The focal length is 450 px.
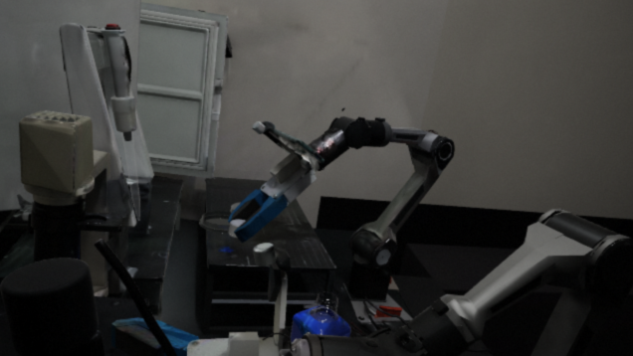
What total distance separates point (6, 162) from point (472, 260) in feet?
4.428

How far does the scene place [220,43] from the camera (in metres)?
1.168

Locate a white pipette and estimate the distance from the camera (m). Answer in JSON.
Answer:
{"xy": [120, 58], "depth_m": 0.707}

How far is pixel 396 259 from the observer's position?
5.292ft

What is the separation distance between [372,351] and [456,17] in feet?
4.022

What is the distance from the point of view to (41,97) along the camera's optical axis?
2.668ft

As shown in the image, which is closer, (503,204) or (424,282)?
(424,282)

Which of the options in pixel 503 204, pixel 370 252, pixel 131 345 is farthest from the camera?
pixel 503 204

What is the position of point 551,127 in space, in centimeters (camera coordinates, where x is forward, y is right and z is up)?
(160.2, 82.1, 17.4)

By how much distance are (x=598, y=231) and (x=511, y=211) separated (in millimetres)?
1245

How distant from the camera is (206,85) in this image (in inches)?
46.72

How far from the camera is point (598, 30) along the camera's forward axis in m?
1.534

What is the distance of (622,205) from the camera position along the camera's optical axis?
1.770 metres

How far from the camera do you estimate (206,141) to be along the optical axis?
122.1 cm

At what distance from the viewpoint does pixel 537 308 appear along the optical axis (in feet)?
4.562

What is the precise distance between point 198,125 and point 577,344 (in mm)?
979

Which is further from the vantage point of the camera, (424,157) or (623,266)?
(424,157)

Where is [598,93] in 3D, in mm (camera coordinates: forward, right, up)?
(1604, 981, 292)
